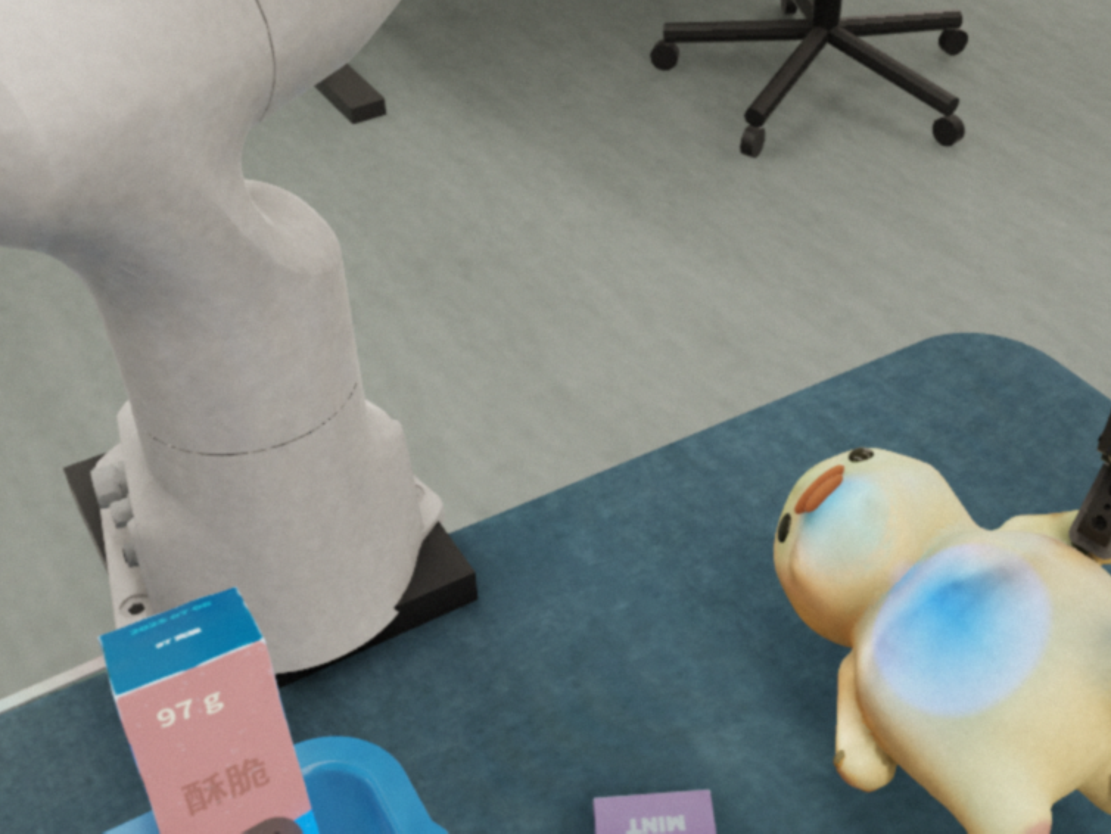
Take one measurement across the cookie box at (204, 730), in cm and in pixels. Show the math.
Real span ≈ 5.3 cm
Endpoints: (131, 751), (282, 708)
Span in the image = √((282 - 131)² + (751 - 708)²) = 157 px
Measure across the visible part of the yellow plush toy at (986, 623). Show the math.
Real span ≈ 13.0 cm
Endpoints: (932, 795), (1021, 516)
Span in the image = √((1021 - 932)² + (795 - 516)²) = 293 px
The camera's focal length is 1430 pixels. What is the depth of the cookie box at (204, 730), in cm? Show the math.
Depth = focal length × real span / span in the image = 1430 × 5.3 / 157 = 48.3 cm
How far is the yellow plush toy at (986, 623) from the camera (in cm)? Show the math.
Depth = focal length × real span / span in the image = 1430 × 13.0 / 293 = 63.4 cm
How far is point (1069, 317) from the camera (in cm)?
223.1
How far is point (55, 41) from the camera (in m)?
0.49
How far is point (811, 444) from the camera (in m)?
0.90
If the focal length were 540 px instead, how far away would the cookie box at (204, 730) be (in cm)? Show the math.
Depth = focal length × real span / span in the image = 540 × 5.3 / 157 = 18.2 cm
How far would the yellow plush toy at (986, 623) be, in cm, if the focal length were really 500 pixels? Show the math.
Depth = focal length × real span / span in the image = 500 × 13.0 / 293 = 22.2 cm
